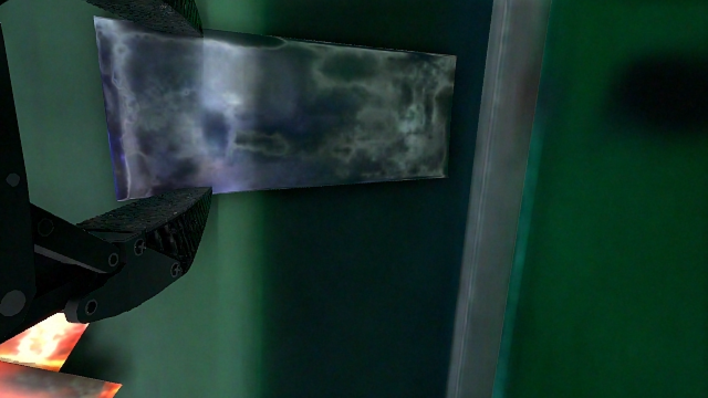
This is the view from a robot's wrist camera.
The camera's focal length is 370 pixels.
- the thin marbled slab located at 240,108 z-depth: 185 millimetres.
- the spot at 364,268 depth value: 246 millimetres.
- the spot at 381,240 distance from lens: 247 millimetres.
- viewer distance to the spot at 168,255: 138 millimetres.
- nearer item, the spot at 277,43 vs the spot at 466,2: The spot at 277,43.
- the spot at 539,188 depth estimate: 287 millimetres.
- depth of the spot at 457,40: 241 millimetres.
